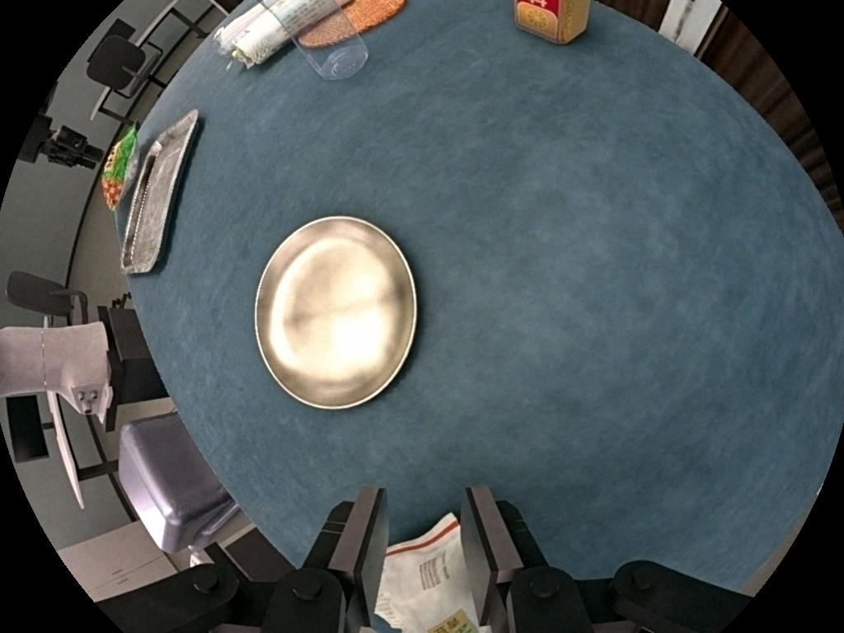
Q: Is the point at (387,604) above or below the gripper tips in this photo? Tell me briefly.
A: The point at (387,604) appears below the gripper tips in the photo.
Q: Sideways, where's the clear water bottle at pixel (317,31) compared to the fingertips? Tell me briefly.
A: Something like 0.088 m to the left.
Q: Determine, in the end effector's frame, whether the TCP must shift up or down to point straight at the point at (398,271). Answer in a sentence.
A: It's up in the gripper's frame.
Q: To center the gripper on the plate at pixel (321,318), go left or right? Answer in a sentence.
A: That's left.
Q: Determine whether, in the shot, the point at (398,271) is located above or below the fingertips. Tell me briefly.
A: The point at (398,271) appears above the fingertips in the shot.
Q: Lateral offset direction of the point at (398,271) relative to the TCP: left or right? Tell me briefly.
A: Confirmed: left.
